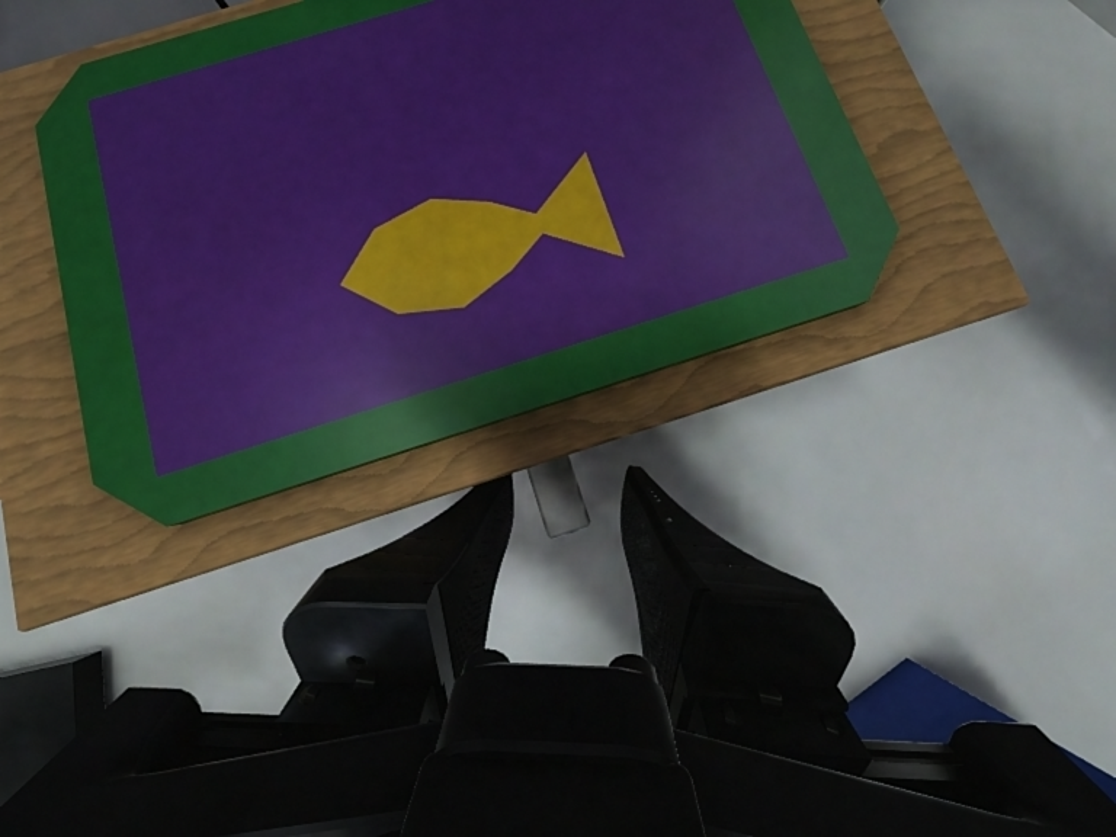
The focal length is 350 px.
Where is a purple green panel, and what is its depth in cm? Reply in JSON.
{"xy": [500, 162], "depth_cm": 9.0}
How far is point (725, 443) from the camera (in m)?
0.185
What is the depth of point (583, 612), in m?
0.176
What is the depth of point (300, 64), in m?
0.094
